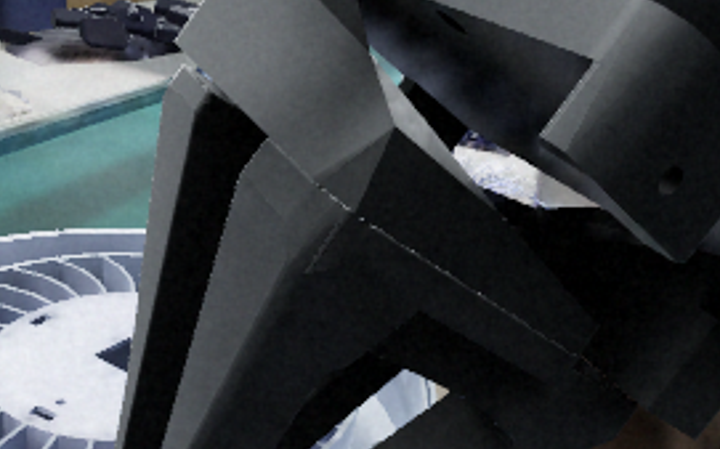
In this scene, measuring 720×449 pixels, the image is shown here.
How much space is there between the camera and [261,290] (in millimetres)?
77

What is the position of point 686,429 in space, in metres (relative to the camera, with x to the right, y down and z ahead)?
(0.044, 0.028, 0.095)

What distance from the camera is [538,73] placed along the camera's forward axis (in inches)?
2.86

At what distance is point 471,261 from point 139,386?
6.1cm

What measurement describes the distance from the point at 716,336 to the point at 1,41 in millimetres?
1736

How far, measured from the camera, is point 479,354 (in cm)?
10.0

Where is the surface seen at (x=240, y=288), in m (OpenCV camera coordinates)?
(-0.013, 0.007, 0.083)

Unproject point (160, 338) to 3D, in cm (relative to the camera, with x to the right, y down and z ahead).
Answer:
(-3.0, 1.8, 11.4)

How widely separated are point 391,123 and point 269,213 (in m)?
0.016

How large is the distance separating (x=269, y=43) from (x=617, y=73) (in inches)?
2.35

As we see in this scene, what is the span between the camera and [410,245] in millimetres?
76

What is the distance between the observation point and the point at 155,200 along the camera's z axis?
0.117 meters

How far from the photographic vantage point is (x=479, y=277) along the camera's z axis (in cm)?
8.2

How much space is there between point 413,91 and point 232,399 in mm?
91

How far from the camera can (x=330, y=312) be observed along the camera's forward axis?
77mm

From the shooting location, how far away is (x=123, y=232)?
0.260 meters

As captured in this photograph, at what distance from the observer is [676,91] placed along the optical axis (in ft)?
0.179
